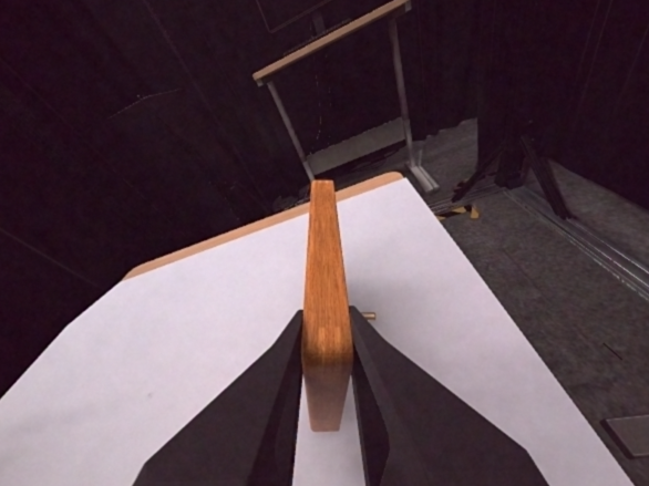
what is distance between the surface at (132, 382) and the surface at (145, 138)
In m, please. 1.709 metres
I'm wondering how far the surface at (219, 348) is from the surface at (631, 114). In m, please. 1.631 metres
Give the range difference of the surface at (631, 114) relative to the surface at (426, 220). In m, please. 0.574 metres
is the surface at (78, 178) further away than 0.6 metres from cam Yes
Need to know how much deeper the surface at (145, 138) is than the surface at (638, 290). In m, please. 0.779 metres
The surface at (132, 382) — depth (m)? 0.306 metres
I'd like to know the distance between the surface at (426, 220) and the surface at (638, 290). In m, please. 1.002 metres
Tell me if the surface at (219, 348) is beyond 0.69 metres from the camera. No
